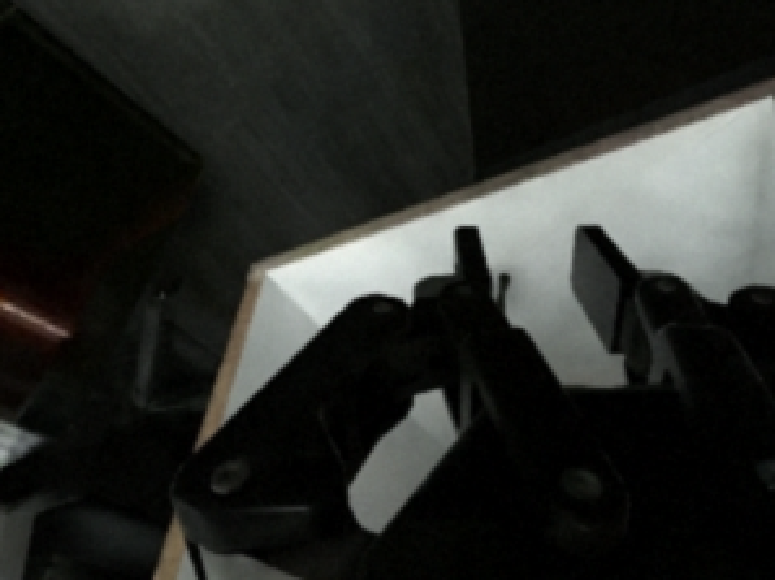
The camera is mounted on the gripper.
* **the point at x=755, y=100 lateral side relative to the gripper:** right
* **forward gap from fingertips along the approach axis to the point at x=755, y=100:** 10 cm
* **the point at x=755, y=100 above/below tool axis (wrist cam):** up 3 cm
